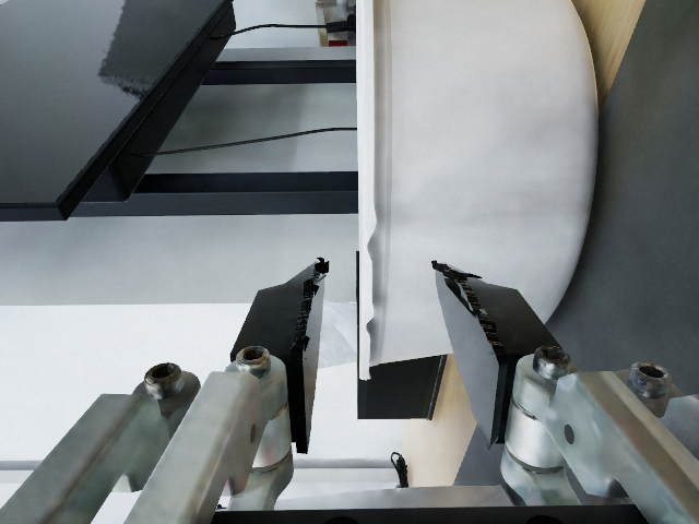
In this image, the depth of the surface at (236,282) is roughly 705 millimeters.
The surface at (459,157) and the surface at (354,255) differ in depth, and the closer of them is the surface at (459,157).
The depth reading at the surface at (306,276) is 115 millimeters.
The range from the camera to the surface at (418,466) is 713 millimeters.
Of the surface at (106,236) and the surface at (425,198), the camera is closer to the surface at (425,198).
